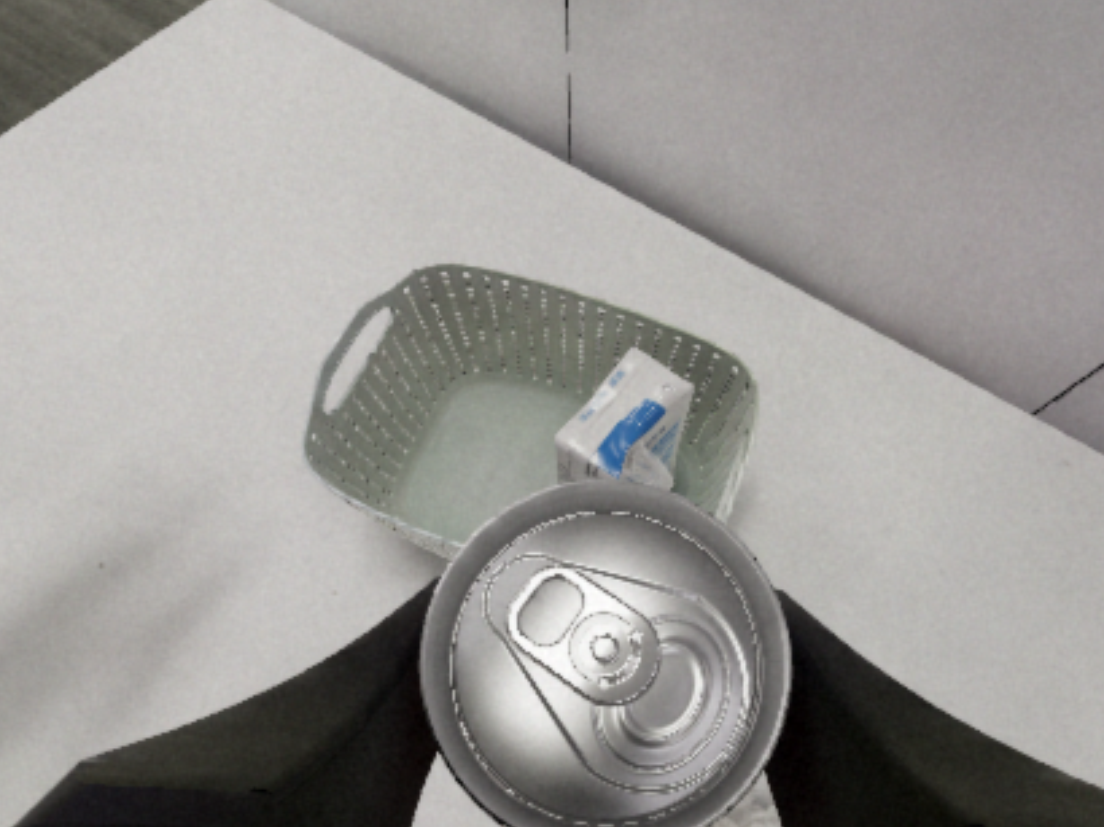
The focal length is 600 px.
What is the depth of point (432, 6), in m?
0.463
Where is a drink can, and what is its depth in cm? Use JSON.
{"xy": [615, 690], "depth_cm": 8.6}
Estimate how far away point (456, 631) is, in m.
0.093
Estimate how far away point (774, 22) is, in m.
0.319
